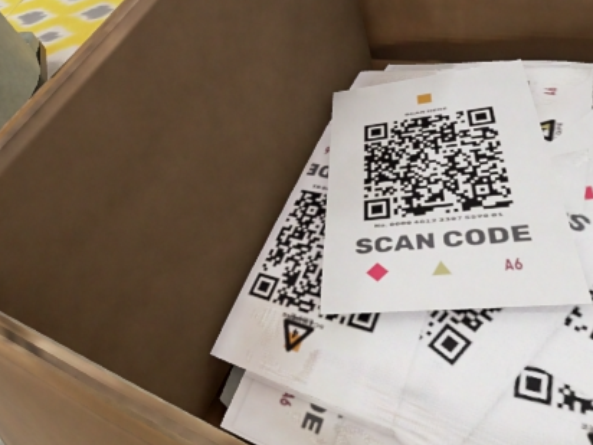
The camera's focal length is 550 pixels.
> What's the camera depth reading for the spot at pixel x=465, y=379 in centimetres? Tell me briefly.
I'd say 22.1 cm.
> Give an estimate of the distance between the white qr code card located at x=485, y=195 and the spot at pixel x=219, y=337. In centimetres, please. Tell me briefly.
Around 14.1 cm, point to point.
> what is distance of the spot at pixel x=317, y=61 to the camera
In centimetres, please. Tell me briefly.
Roughly 30.9 cm.
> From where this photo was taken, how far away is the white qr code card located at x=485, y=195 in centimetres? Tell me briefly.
The white qr code card located at x=485, y=195 sits about 25.6 cm away.
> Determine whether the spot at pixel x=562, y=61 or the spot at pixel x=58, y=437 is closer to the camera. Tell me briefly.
Looks like the spot at pixel x=58, y=437.
